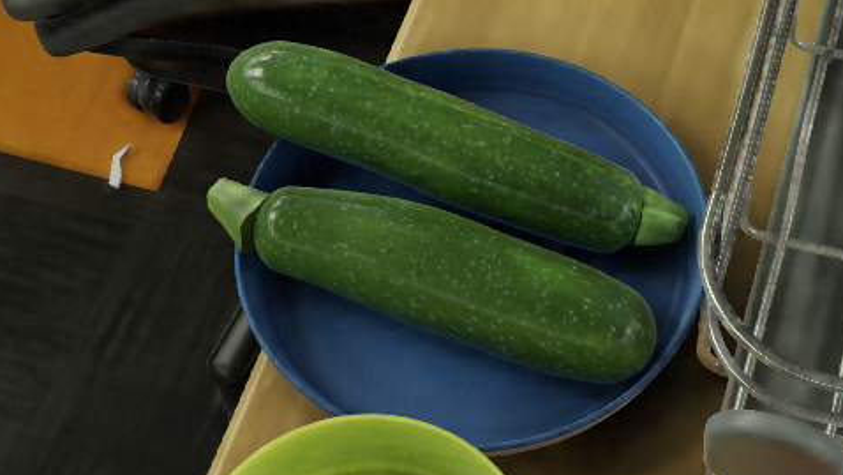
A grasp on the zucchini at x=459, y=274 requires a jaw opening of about 0.05 m.
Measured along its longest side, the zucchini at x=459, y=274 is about 0.19 m.
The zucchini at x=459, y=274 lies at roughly 0.61 m from the camera.
